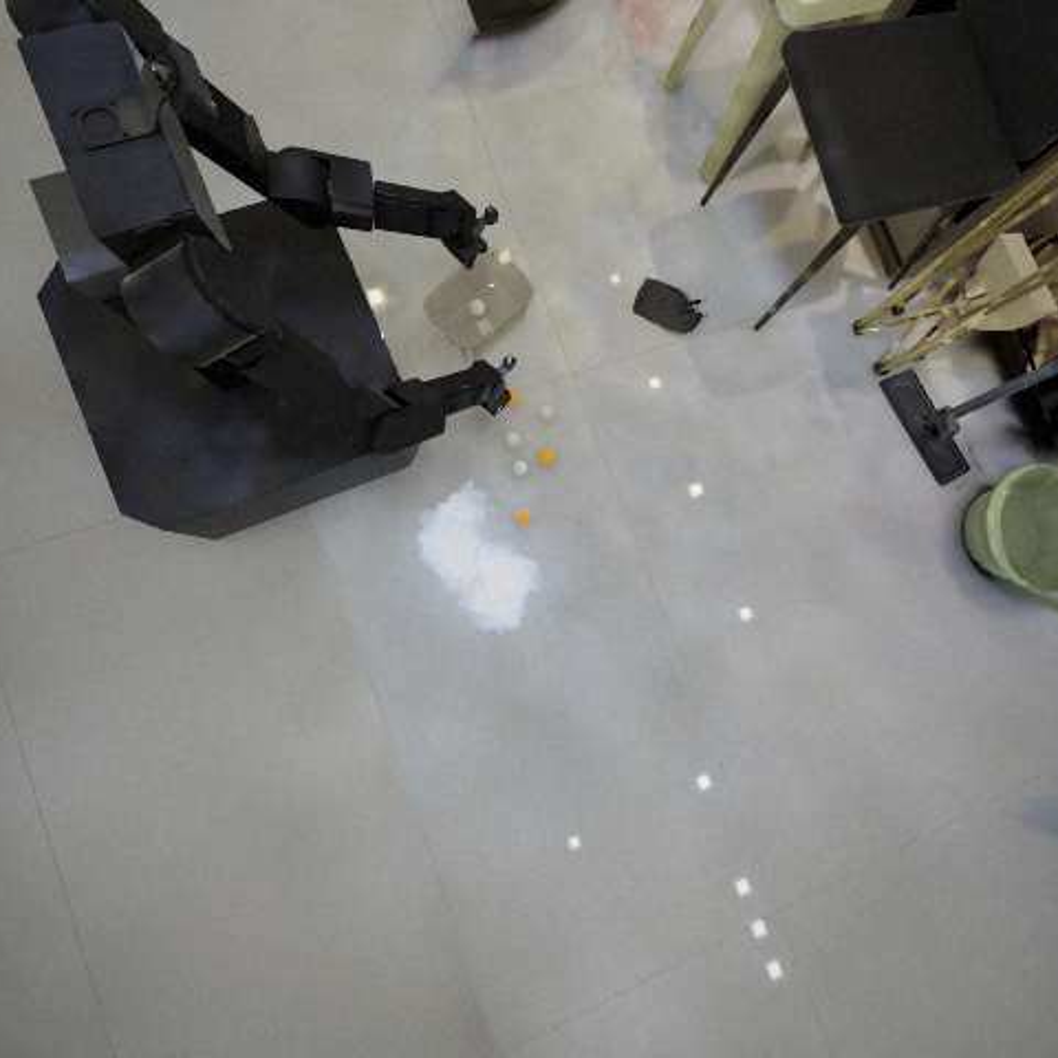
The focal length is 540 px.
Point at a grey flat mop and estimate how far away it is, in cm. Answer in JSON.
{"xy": [904, 386], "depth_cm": 159.3}
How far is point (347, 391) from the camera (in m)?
0.88
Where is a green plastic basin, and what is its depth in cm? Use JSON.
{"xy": [1052, 549], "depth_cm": 154.8}
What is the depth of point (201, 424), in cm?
110.9
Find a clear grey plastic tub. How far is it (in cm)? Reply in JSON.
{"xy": [446, 314], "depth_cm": 143.6}
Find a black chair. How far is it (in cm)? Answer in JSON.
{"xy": [940, 102], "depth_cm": 113.3}
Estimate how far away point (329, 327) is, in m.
1.16
